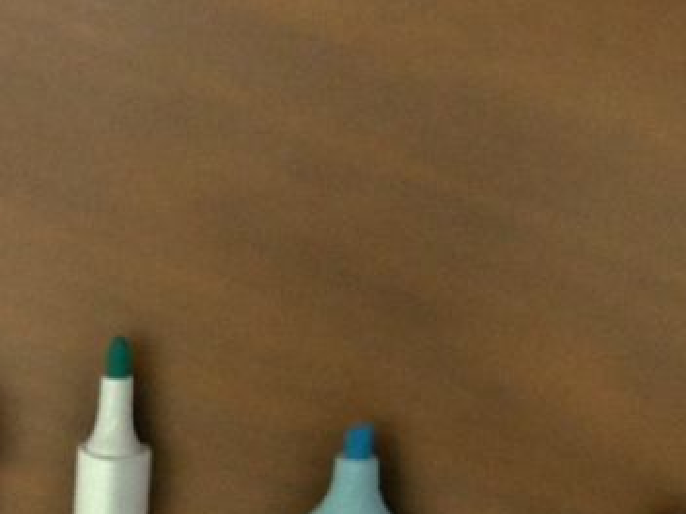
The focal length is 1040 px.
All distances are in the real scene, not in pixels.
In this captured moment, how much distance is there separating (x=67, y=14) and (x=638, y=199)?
4.09 inches

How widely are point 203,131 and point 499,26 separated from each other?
2.12 inches

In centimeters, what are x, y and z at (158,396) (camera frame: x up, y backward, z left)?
(-2.5, -18.6, 3.3)

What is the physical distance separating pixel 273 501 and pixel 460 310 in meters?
0.049

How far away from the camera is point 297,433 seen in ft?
0.612

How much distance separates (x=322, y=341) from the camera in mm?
185

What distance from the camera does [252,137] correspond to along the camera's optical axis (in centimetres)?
18.2

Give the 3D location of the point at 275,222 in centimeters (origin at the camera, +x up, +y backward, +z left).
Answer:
(0.6, -18.3, 1.2)

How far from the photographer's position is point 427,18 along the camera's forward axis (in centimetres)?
18.0

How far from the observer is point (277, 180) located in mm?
182

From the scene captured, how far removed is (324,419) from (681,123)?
81 mm

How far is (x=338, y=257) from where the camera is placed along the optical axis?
0.603ft

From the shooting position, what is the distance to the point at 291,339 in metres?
0.185

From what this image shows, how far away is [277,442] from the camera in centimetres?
18.7

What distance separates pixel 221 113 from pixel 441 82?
38mm

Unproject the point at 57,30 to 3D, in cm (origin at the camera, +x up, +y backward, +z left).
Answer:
(3.9, -18.0, 4.9)

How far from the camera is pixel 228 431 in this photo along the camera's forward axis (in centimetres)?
18.6

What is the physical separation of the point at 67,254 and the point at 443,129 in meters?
0.070
